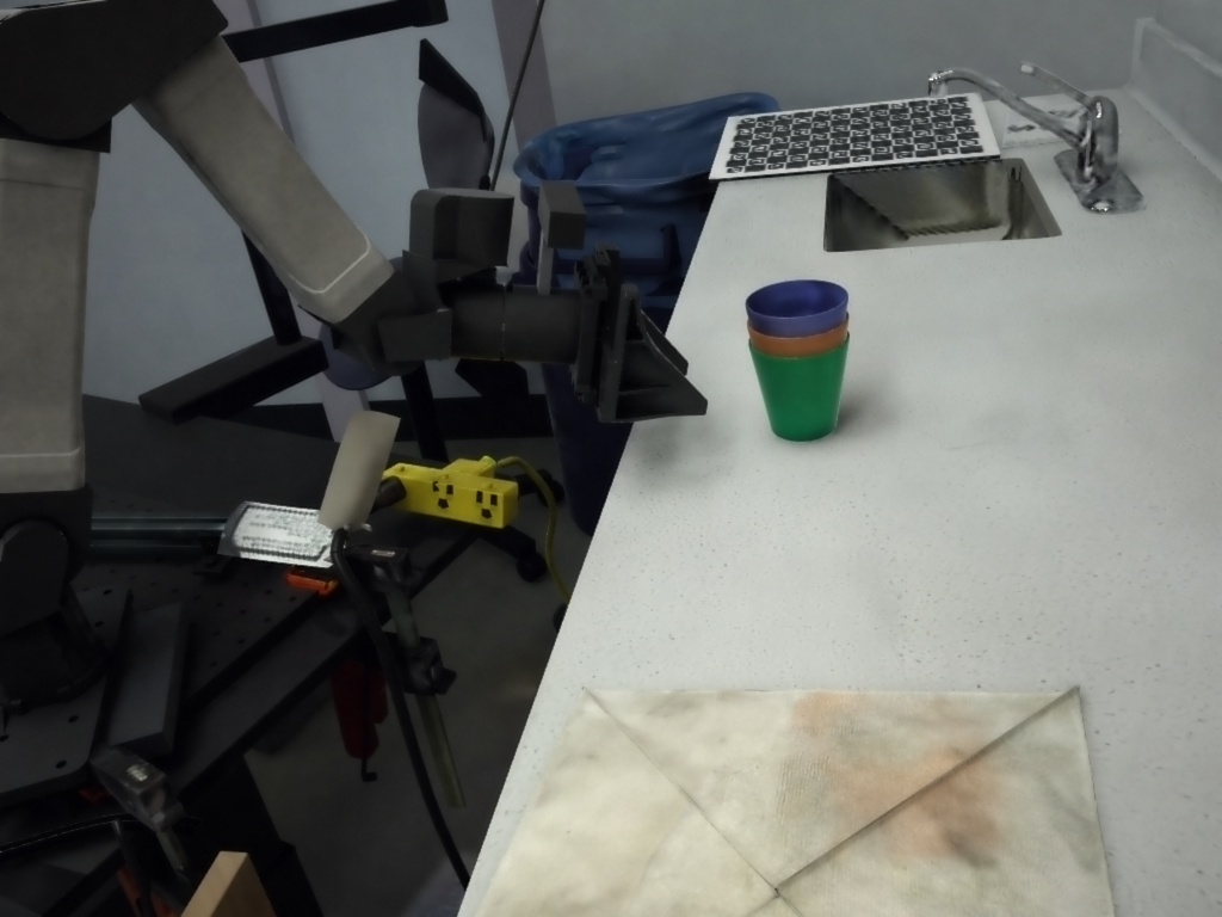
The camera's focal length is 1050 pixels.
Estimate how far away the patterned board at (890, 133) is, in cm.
153.5
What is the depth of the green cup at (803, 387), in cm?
80.4
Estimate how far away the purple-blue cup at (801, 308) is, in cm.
78.8
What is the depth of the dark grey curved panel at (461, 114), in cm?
213.0
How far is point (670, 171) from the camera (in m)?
2.202
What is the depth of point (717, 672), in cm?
61.9
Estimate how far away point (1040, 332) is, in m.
0.952
